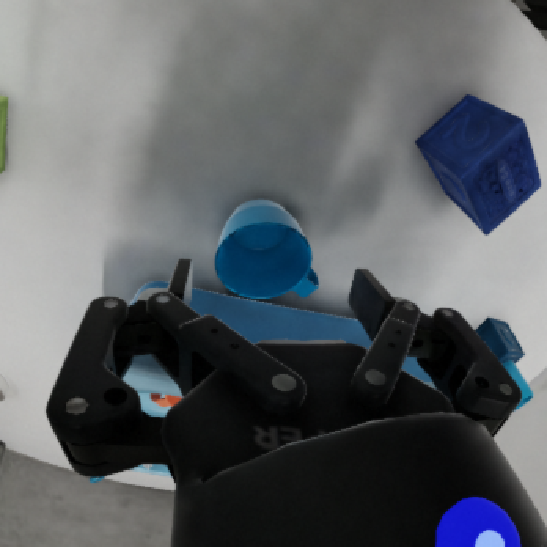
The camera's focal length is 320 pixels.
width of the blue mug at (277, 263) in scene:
53 millimeters.
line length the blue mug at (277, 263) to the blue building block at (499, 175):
149 millimeters.
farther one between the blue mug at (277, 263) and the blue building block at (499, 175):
The blue mug.
